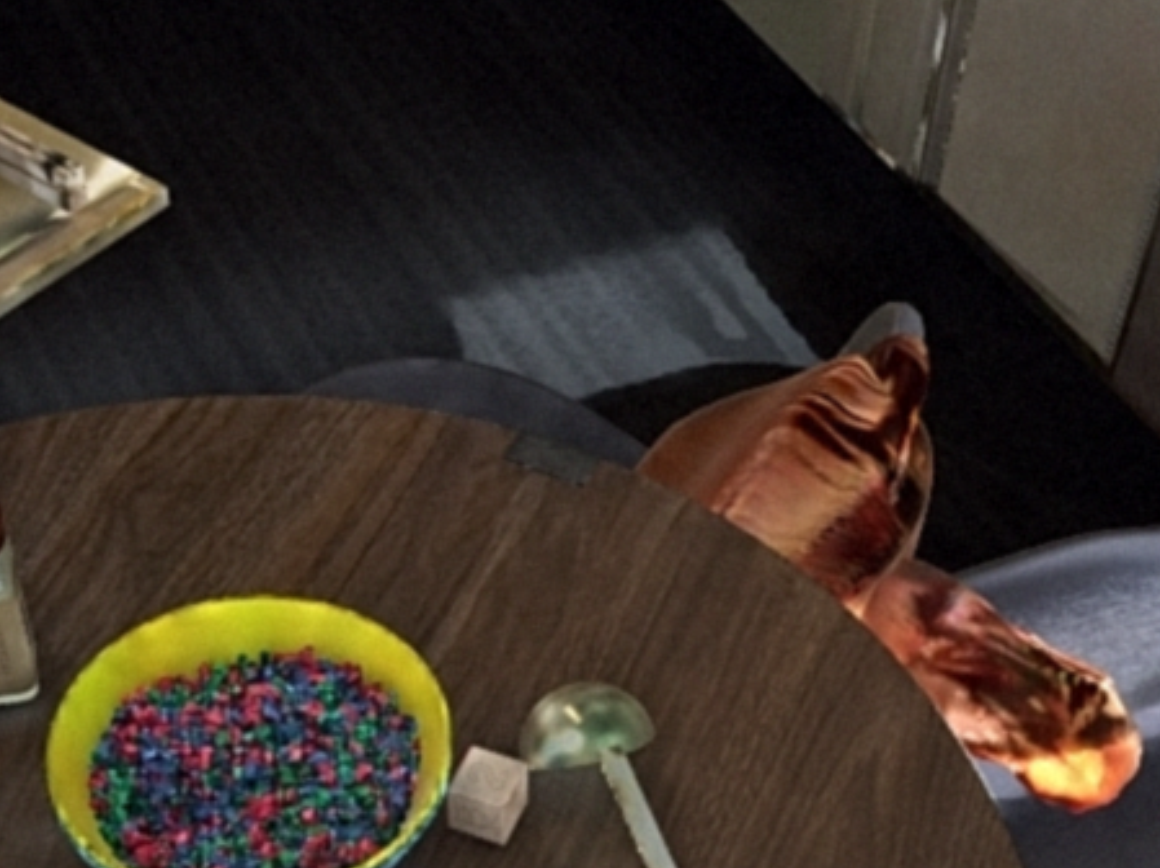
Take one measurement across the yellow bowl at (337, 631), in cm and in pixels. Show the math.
Physical span ≈ 17.6 cm
Opposite edges: (47, 751), (451, 751)
Span in the image = 451 - 47 = 404 px
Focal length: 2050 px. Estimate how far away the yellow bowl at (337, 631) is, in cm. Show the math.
Depth = focal length · physical span / span in the image = 2050 · 17.6 / 404 = 89.3 cm
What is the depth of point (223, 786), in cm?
94.7
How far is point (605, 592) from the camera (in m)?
1.080
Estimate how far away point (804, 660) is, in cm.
105.7
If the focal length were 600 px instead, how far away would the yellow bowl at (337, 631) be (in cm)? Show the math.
Depth = focal length · physical span / span in the image = 600 · 17.6 / 404 = 26.1 cm
